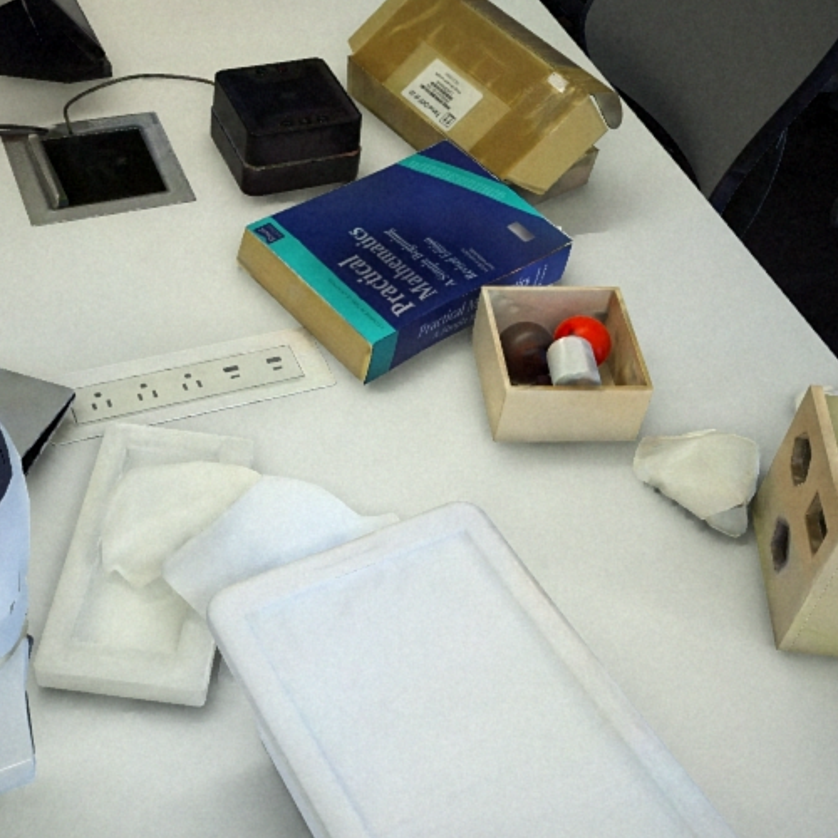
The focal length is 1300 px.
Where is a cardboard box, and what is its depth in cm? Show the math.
Pixel: (414, 82)
Edge pixels: (370, 15), (589, 174)
Size in the image = sqrt((589 - 370)**2 + (174 - 15)**2) = 271 px
Actual size ~ 29.2 cm
Depth = focal length * actual size / size in the image = 1300 * 29.2 / 271 = 140.1 cm
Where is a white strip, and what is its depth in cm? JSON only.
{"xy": [208, 382], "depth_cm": 108.6}
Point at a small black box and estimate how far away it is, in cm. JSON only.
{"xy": [302, 103], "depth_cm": 125.6}
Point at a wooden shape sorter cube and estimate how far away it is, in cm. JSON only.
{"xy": [812, 513], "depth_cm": 91.7}
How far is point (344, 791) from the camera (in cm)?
71.2
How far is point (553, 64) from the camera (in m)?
1.261
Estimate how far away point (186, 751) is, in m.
0.855
